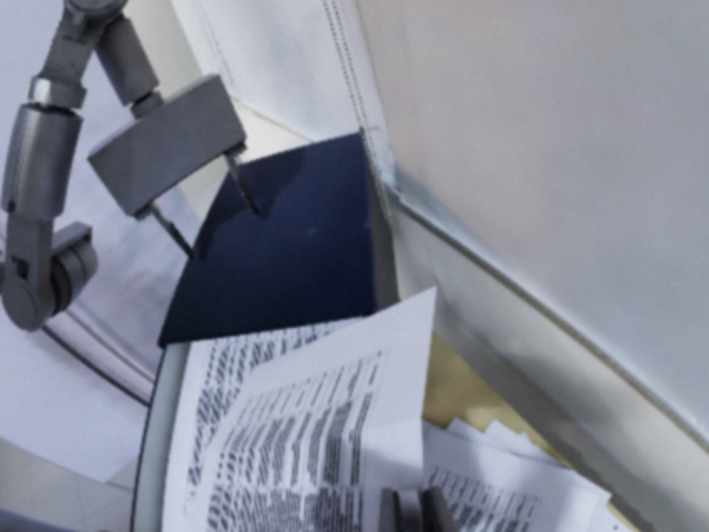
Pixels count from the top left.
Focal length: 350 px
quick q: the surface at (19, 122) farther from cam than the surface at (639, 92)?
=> yes
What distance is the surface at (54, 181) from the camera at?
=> 22.4 cm
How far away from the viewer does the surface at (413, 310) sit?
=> 23.6 cm
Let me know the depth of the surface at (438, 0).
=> 24.5 cm
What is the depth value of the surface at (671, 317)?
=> 21.0 cm
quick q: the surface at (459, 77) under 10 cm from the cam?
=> no
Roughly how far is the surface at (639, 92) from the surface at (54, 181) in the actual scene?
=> 45.2 cm
